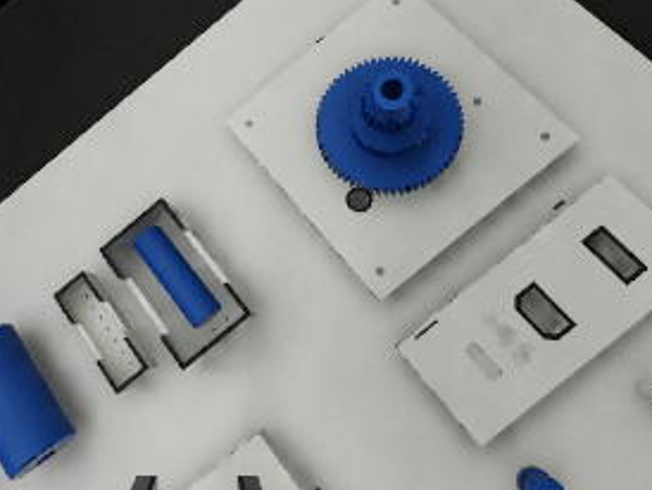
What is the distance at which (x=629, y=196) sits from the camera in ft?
0.837

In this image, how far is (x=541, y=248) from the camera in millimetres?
253

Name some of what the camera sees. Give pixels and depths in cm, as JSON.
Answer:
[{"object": "small blue gear", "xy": [386, 89], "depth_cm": 22.7}, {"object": "large blue gear", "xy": [419, 162], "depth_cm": 24.8}, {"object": "thick blue cylinder", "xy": [8, 372], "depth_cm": 23.0}]

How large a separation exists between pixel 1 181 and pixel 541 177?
0.266m

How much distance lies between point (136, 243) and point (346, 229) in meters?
0.095

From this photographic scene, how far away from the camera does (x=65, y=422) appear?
0.238 metres

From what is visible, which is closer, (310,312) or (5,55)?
(310,312)

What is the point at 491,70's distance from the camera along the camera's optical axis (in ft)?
0.861

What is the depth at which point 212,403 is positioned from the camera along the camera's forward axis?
0.256m

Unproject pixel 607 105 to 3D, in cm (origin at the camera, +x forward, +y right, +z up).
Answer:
(26.9, 11.9, 6.2)

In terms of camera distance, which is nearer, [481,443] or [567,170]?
[481,443]

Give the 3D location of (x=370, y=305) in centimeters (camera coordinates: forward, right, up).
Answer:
(26.0, 1.7, -2.6)

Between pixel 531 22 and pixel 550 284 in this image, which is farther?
pixel 531 22

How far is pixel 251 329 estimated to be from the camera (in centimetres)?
25.9

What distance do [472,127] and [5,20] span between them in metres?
0.261

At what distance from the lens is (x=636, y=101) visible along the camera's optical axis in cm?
26.9

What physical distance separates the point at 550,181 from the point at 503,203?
0.071 feet

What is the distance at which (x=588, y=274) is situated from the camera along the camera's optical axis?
252 mm
